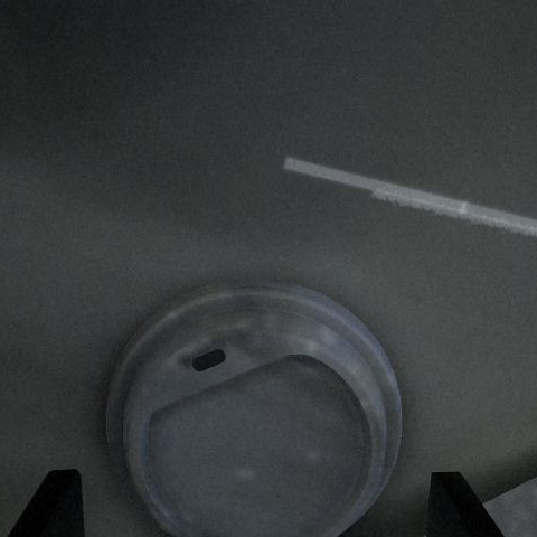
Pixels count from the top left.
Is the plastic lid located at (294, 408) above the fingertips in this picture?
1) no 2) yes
2) yes

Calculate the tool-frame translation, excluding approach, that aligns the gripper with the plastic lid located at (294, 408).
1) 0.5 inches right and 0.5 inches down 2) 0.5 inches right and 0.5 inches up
2) 0.5 inches right and 0.5 inches up

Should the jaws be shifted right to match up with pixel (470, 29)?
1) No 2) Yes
2) Yes

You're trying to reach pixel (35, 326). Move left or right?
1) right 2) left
2) left

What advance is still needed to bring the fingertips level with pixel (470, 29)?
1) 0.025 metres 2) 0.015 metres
1) 0.025 metres

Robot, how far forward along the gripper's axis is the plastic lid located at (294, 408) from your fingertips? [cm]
1.1 centimetres

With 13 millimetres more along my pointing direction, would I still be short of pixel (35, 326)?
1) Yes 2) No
1) Yes

